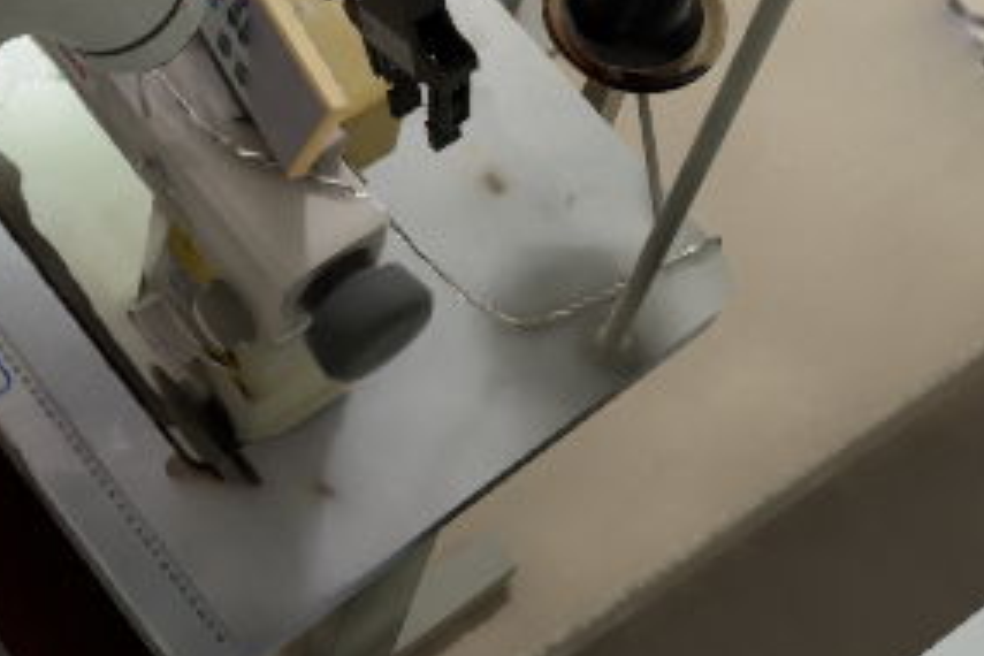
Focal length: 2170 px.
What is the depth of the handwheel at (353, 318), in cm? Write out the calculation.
True size ≈ 7.8 cm
Edge pixels: (311, 355), (411, 269)
Apparent size = √((411 - 311)² + (355 - 269)²) = 132 px
Distance = focal length · true size / apparent size = 2170 · 7.8 / 132 = 128.2 cm
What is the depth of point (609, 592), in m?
2.296
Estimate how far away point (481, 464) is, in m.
1.466
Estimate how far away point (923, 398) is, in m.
2.382
